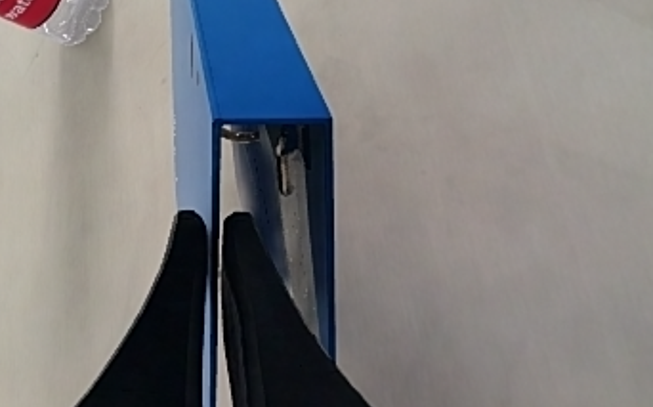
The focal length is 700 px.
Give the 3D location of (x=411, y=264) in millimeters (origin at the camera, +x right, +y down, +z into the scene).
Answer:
(33, 25, 303)

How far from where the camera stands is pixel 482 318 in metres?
0.283

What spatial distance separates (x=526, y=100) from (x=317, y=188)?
0.172m

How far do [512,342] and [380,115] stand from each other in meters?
0.111

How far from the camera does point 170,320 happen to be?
10.5cm

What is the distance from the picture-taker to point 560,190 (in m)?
0.276

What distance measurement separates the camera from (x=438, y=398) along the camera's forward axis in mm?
287

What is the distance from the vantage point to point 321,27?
353mm

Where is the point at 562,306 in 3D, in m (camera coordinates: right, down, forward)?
(0.080, 0.035, 0.268)

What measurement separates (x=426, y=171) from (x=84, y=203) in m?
0.239

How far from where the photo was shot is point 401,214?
30.9 centimetres

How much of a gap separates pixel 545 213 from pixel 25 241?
1.147ft

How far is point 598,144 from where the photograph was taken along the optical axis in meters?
0.272

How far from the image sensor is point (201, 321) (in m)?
0.107

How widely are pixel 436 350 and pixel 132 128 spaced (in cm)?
23.5

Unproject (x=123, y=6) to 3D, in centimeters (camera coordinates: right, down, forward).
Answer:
(-14.0, -13.6, 45.6)

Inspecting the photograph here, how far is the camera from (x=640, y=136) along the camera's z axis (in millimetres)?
265
